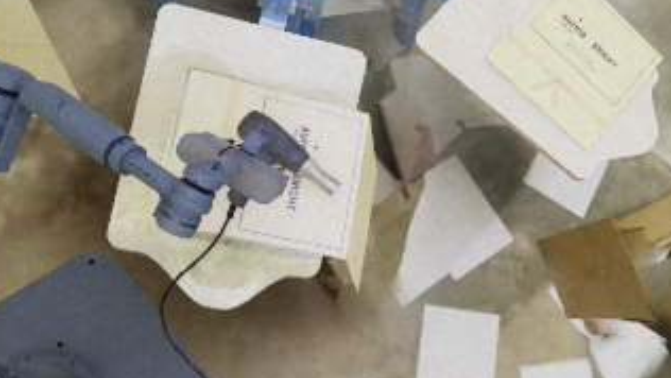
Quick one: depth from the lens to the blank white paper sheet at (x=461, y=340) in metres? 2.35 m
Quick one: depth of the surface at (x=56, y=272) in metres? 1.95 m
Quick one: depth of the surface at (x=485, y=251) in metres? 2.44 m
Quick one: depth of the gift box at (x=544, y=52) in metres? 1.60 m
